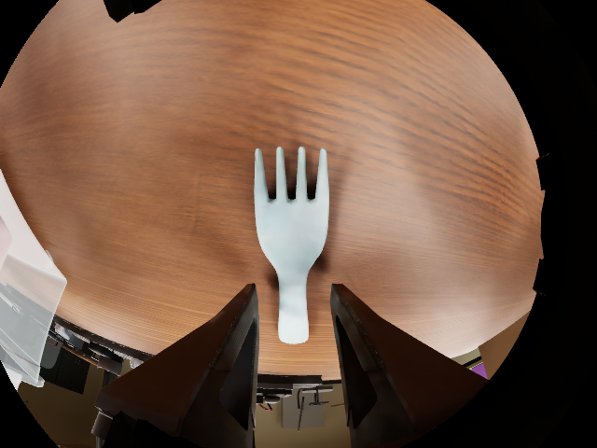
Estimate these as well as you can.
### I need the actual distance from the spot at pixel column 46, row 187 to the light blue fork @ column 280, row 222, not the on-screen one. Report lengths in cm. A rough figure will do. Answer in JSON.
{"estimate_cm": 13}

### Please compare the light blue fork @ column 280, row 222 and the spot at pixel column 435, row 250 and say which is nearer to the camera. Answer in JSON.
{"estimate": "light blue fork @ column 280, row 222"}

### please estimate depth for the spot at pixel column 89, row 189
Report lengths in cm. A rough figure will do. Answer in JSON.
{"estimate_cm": 7}

